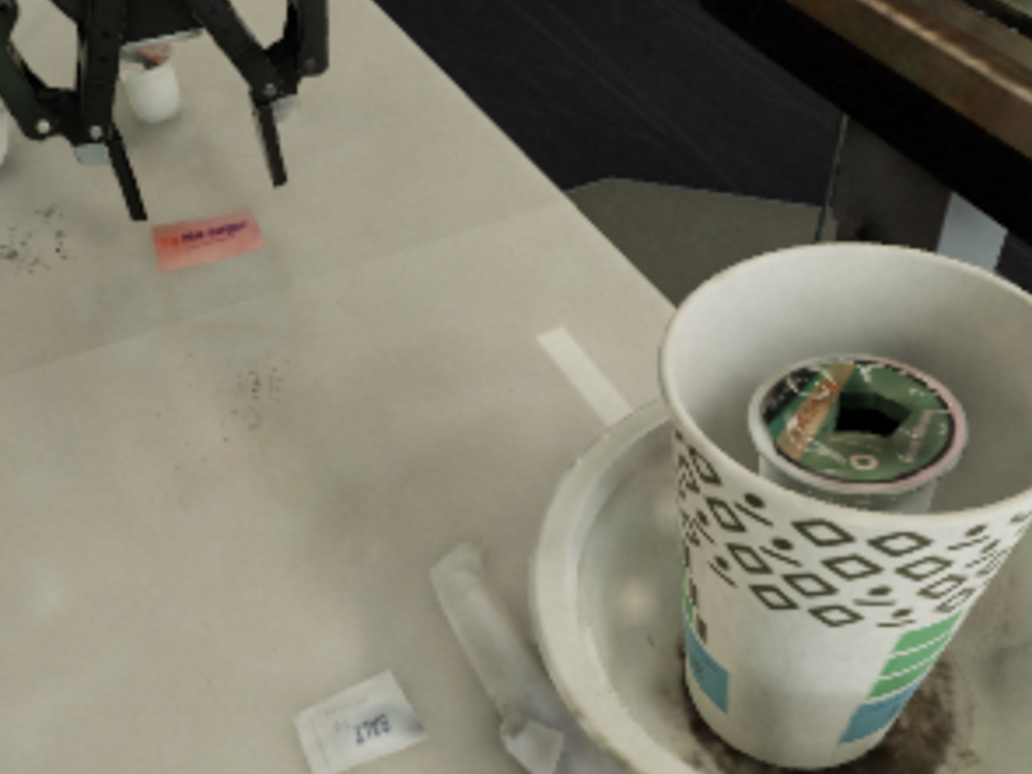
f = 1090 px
[INFO] the salt packet @ <372, 726> grip opening (m): 0.033
[INFO] the pink packet @ <232, 239> depth from viewpoint (m): 0.487
